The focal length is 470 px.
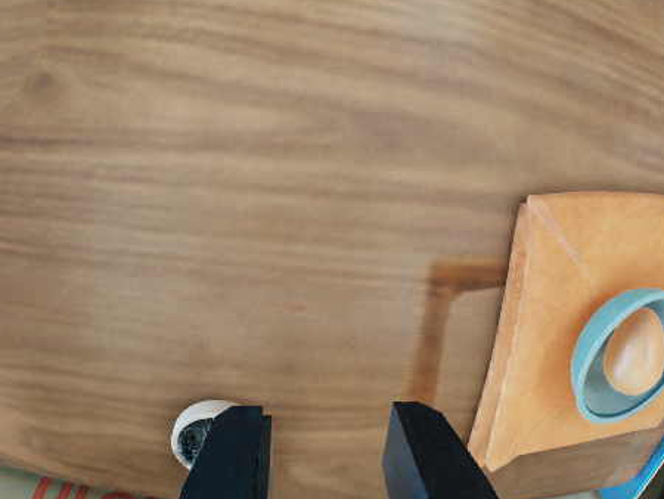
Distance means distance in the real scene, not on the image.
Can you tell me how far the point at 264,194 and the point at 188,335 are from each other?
2.72 inches

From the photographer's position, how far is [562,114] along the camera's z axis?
0.549ft

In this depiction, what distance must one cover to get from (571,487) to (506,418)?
0.118 metres

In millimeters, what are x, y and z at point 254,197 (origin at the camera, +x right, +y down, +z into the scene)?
(-28, -19, 168)

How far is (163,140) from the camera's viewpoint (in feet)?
0.514

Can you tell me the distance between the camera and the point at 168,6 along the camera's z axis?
139 mm

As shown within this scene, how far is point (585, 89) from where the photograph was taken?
16.4 cm

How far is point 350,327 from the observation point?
0.193m

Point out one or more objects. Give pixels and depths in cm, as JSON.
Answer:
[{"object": "orange egg", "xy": [633, 363], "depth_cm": 17.5}]

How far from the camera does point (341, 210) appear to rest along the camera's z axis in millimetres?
173

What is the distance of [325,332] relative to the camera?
193 millimetres

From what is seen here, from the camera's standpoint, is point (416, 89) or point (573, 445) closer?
point (416, 89)

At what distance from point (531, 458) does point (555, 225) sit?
0.488 feet

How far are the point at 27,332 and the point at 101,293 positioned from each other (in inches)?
1.89

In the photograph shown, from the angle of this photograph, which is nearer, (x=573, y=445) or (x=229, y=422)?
(x=229, y=422)

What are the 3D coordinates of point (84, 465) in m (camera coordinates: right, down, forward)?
(-0.132, 0.120, 0.214)

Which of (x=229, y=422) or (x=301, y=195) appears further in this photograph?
(x=301, y=195)

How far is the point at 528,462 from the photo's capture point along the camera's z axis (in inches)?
9.53
